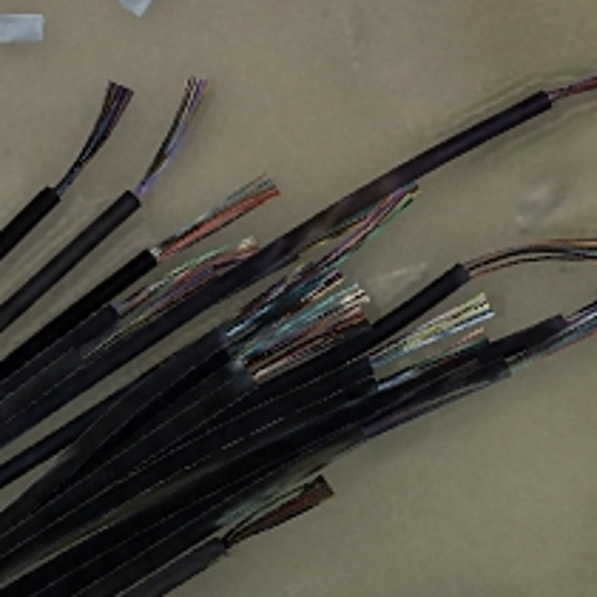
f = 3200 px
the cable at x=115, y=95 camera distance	82.0 centimeters
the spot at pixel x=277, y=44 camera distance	82.4 centimeters
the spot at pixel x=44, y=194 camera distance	80.5 centimeters
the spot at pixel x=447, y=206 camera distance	79.5 centimeters
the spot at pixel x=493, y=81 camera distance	81.0 centimeters
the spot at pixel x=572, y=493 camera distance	75.3 centimeters
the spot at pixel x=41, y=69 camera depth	83.1 centimeters
